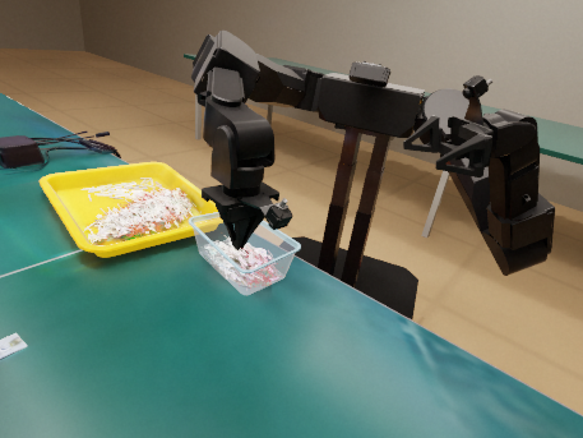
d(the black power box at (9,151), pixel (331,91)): 76.8 cm
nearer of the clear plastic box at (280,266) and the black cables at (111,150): the clear plastic box
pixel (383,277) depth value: 154.9 cm
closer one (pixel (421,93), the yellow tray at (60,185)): the yellow tray at (60,185)
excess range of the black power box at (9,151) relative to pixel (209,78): 24.3 cm
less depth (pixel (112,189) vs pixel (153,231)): pixel (153,231)
